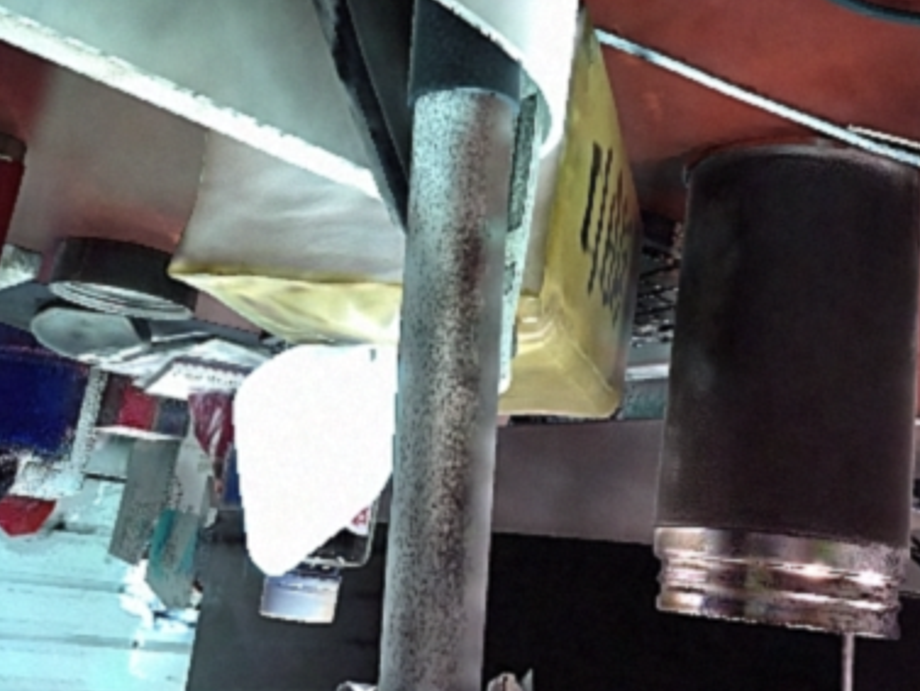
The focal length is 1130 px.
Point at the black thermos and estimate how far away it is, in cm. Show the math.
Position in the image: (806, 282)
Edge pixels: (773, 624), (817, 137)
Span in pixels = √((817 - 773)² + (624 - 137)²) = 489 px
Actual span ≈ 14.9 cm
Distance from the camera = focal length · actual span / span in pixels = 1130 · 14.9 / 489 = 34.4 cm
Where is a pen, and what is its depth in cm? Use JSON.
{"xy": [420, 570], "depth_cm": 9.9}
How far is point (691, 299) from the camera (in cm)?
37.0
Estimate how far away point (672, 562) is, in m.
0.350
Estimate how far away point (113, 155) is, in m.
0.474
